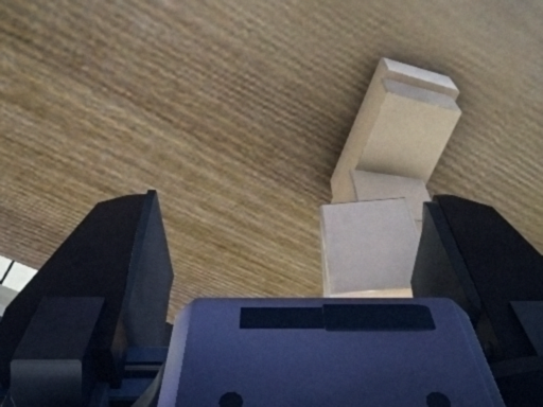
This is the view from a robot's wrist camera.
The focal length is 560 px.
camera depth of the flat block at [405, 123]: 0.206 meters
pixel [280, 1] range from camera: 0.212 meters
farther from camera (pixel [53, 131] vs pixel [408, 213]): Pixel [53, 131]
